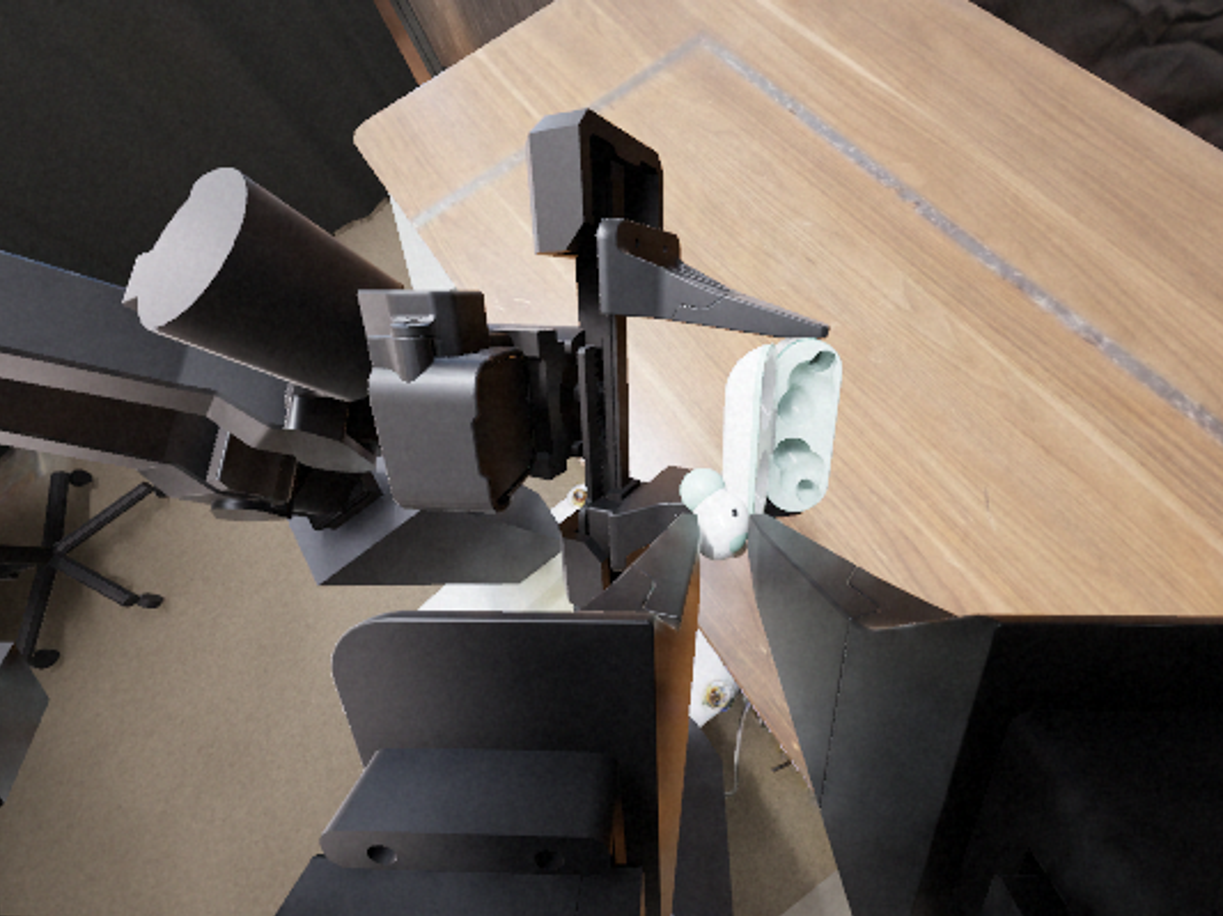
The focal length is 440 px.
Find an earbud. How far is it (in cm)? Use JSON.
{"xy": [710, 492], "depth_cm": 10.7}
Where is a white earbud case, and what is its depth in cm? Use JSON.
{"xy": [767, 393], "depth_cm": 14.6}
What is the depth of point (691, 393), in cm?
46.3
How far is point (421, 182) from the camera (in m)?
0.59
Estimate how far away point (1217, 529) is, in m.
0.38
